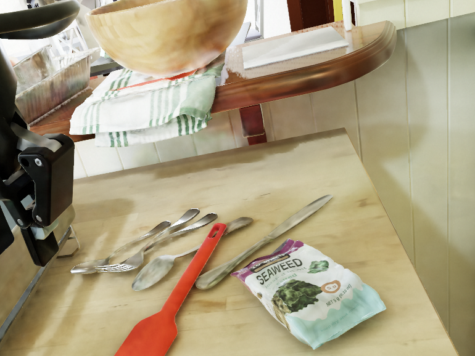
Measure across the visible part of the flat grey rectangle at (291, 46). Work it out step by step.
Actual span: about 16.6 cm
Opposite edges: (243, 58), (340, 35)
Span in pixels = sqrt((340 - 243)^2 + (58 - 35)^2) = 100 px
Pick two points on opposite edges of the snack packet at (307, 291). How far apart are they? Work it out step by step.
Actual span: about 8.3 cm
Opposite edges: (278, 322), (336, 263)
Span in pixels = sqrt((336 - 278)^2 + (322 - 263)^2) = 83 px
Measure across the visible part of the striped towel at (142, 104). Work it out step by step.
Actual span: about 24.1 cm
Opposite edges: (71, 118), (215, 91)
Span in pixels = sqrt((215 - 71)^2 + (118 - 91)^2) = 147 px
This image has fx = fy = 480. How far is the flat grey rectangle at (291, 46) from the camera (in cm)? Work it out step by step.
Depth = focal length * actual span / span in pixels = 480 * 16.6 / 100 = 79.7 cm
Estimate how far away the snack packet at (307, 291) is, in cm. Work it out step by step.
Depth = focal length * actual span / span in pixels = 480 * 8.3 / 83 = 48.0 cm
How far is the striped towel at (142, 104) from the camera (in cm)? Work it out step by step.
Depth = focal length * actual span / span in pixels = 480 * 24.1 / 147 = 78.7 cm
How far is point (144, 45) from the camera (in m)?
0.732
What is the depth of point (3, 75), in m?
0.278
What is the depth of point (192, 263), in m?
0.593
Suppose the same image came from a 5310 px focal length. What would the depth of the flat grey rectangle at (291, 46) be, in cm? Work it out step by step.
Depth = focal length * actual span / span in pixels = 5310 * 16.6 / 100 = 881.5 cm
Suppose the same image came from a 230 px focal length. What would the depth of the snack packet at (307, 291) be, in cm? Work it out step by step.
Depth = focal length * actual span / span in pixels = 230 * 8.3 / 83 = 23.0 cm
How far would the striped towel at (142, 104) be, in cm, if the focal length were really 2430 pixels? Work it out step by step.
Depth = focal length * actual span / span in pixels = 2430 * 24.1 / 147 = 398.4 cm
